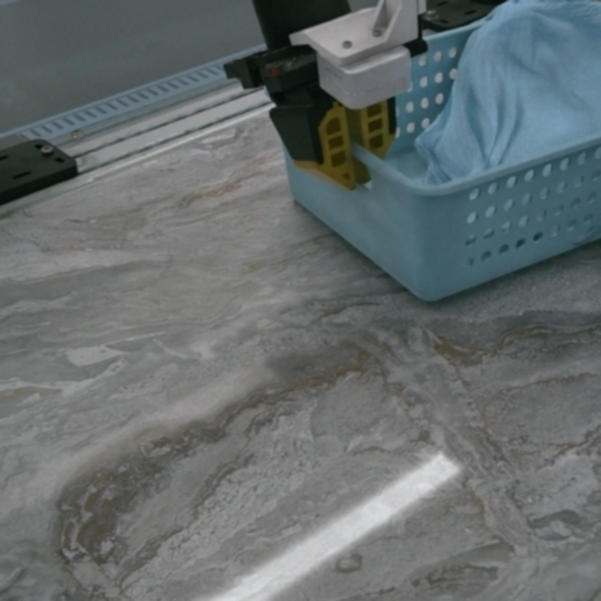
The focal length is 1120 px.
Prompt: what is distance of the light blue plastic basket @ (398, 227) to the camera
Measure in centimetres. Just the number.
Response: 70.0

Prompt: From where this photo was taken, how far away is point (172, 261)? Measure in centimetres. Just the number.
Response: 77.8

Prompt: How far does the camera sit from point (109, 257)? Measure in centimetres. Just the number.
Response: 78.8

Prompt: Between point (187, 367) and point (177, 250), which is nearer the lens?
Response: point (187, 367)

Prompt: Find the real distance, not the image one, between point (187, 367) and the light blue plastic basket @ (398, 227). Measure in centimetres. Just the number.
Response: 15.7

